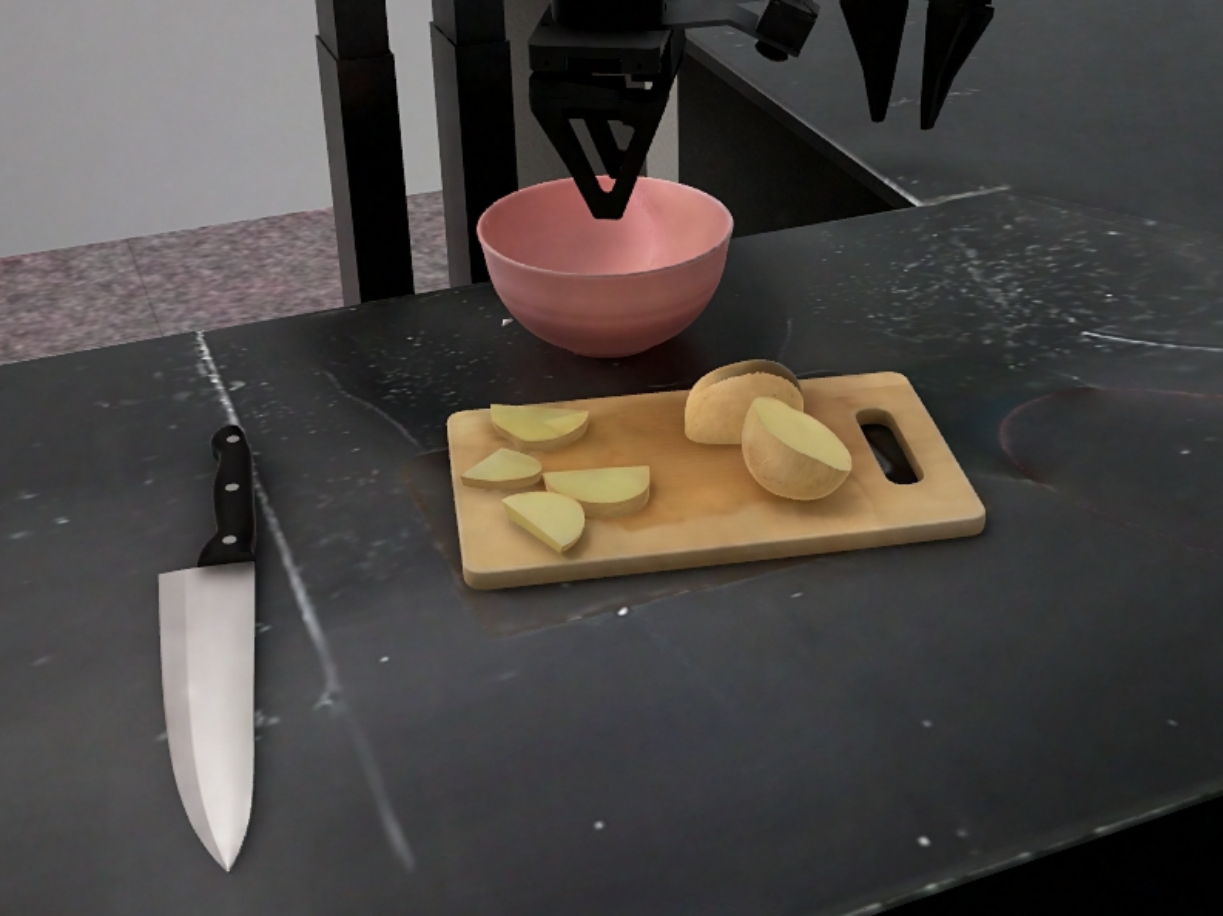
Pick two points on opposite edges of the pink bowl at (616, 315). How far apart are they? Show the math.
Real size ≈ 13.6 cm
Edge pixels: (487, 267), (724, 267)
Size in the image = 724 - 487 = 237 px
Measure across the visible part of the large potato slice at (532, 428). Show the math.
Real size ≈ 4.9 cm
Edge pixels: (493, 426), (584, 432)
Size in the image = √((584 - 493)² + (432 - 426)²) = 91 px
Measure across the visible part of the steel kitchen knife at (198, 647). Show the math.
Real size ≈ 4.2 cm
Edge pixels: (160, 647), (254, 647)
Size in the image = 254 - 160 = 94 px
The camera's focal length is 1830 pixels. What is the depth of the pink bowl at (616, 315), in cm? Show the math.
Depth = focal length × real size / size in the image = 1830 × 13.6 / 237 = 105.0 cm
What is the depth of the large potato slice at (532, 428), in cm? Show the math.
Depth = focal length × real size / size in the image = 1830 × 4.9 / 91 = 98.5 cm
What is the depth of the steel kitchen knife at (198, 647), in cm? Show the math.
Depth = focal length × real size / size in the image = 1830 × 4.2 / 94 = 81.8 cm
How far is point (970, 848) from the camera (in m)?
0.713
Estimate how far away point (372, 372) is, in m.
1.060
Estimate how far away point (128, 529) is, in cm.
90.8
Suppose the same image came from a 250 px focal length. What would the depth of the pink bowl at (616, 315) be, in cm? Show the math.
Depth = focal length × real size / size in the image = 250 × 13.6 / 237 = 14.3 cm
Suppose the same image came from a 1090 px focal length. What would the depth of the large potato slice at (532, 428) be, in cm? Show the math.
Depth = focal length × real size / size in the image = 1090 × 4.9 / 91 = 58.7 cm
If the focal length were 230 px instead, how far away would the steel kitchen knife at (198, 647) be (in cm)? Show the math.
Depth = focal length × real size / size in the image = 230 × 4.2 / 94 = 10.3 cm
